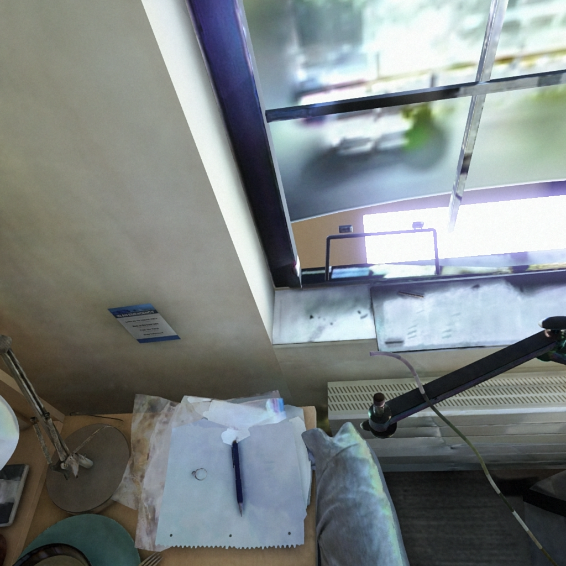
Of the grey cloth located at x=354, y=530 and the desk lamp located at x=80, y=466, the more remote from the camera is the desk lamp.
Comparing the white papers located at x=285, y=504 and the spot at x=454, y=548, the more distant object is the spot at x=454, y=548.
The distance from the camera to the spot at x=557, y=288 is 100.8 centimetres.
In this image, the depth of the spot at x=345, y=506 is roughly 70.4 centimetres.
